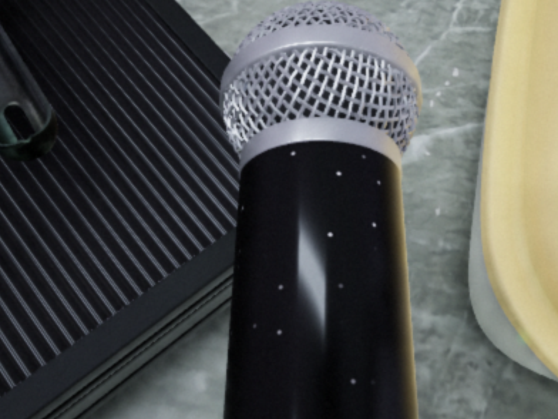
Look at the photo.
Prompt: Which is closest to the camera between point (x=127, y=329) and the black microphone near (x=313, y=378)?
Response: the black microphone near (x=313, y=378)

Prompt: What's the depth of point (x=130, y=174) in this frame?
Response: ~7.9 in

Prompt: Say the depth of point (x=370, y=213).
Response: ~4.0 in

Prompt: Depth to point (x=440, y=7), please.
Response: ~13.2 in

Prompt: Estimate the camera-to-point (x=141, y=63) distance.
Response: ~8.7 in

